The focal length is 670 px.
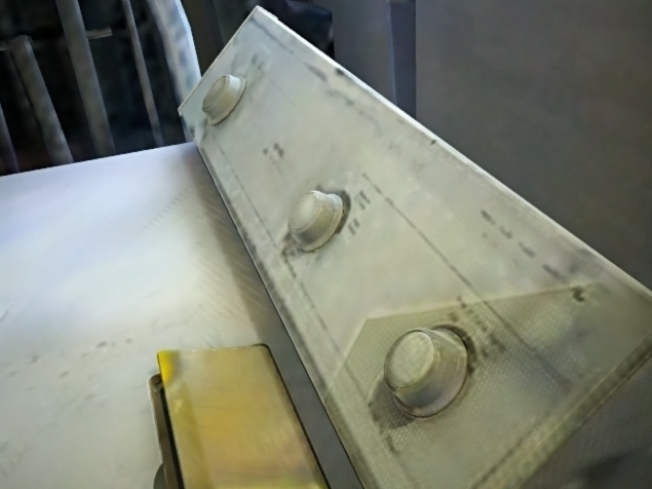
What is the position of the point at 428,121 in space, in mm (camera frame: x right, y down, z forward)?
(172, -206, 1128)

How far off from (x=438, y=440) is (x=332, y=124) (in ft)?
1.03

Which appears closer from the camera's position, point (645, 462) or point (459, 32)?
point (645, 462)

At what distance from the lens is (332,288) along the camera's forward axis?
0.46 m

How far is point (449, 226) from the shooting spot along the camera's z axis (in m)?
0.41

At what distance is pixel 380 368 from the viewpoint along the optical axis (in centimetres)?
39.3

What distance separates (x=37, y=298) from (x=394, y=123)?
374 millimetres

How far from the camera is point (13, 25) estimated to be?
3.623ft

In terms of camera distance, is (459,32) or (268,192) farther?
(459,32)

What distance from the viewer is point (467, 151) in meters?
1.03

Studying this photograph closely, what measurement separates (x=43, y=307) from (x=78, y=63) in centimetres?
59.4

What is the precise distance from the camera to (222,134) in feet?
2.45

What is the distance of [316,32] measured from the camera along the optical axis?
143.8 centimetres

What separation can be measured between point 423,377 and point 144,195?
54.4cm

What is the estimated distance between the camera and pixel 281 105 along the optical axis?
2.194 feet

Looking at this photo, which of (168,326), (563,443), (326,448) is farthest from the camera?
(168,326)

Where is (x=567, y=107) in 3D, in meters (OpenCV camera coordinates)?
(0.282, -0.160, 0.786)
